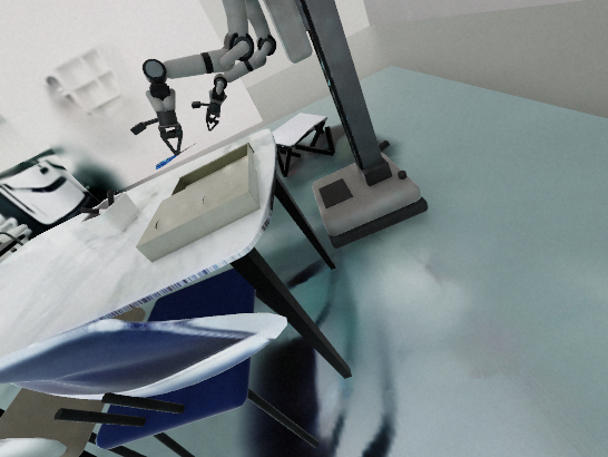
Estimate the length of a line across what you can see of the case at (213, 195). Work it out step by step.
True size ~ 25.5 cm
Edge pixels: (145, 230), (257, 174)
Size in pixels = sqrt((257 - 145)**2 + (230 - 174)**2) = 125 px
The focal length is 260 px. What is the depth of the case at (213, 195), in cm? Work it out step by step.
Distance from the camera = focal length * true size / size in pixels = 260 * 25.5 / 125 = 53.0 cm
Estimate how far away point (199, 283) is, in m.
0.861
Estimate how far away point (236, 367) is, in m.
0.578
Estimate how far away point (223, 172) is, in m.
0.620
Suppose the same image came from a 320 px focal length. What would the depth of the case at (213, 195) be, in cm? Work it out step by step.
Distance from the camera = focal length * true size / size in pixels = 320 * 25.5 / 125 = 65.3 cm
